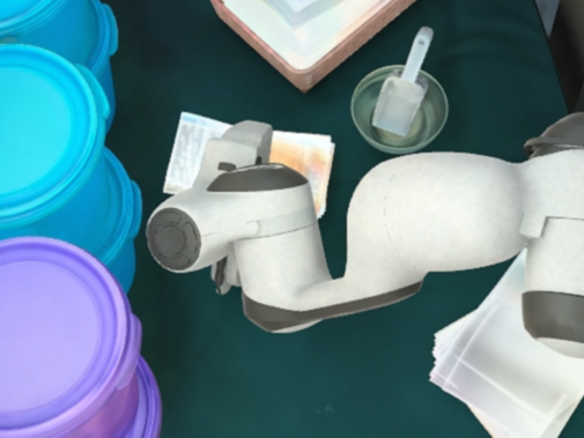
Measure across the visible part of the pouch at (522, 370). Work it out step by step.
Physical span ≈ 14.4 cm
Endpoints: (470, 337), (576, 405)
Span in pixels = √((576 − 470)² + (405 − 337)²) = 126 px
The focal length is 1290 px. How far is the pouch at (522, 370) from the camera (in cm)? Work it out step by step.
Distance from the camera = focal length × physical span / span in pixels = 1290 × 14.4 / 126 = 147.4 cm
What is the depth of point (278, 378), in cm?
157.9
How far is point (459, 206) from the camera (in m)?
1.102
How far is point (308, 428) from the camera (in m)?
1.550
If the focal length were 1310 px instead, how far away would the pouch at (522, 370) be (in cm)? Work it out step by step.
Distance from the camera = focal length × physical span / span in pixels = 1310 × 14.4 / 126 = 149.7 cm
